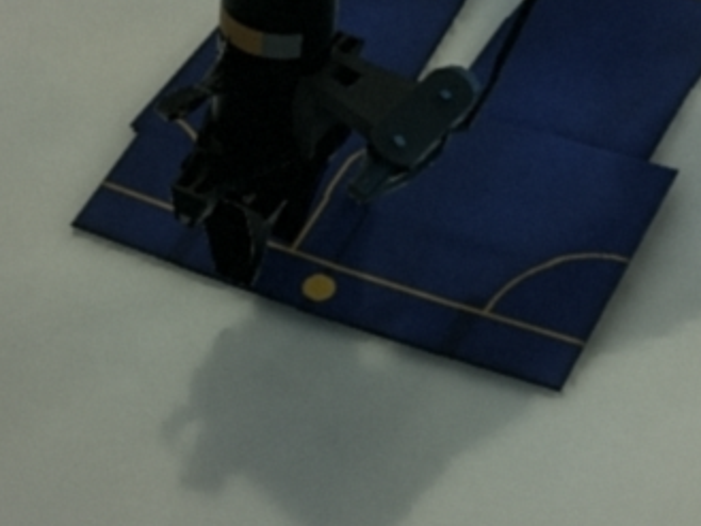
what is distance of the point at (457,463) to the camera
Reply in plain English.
The camera sees the point at (457,463) at a depth of 225 cm.
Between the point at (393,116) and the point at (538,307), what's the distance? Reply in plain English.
Taking depth into account, the point at (393,116) and the point at (538,307) are 15 cm apart.
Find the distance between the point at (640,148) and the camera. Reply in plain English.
The distance from the camera to the point at (640,148) is 238 cm.
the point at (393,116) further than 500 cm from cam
no
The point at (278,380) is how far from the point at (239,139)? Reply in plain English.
The distance of the point at (239,139) from the point at (278,380) is about 13 cm.
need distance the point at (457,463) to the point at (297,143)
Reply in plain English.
The point at (457,463) and the point at (297,143) are 18 cm apart.
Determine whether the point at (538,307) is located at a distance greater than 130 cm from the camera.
yes
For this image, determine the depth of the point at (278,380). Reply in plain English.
From where the picture was taken, the point at (278,380) is about 229 cm away.
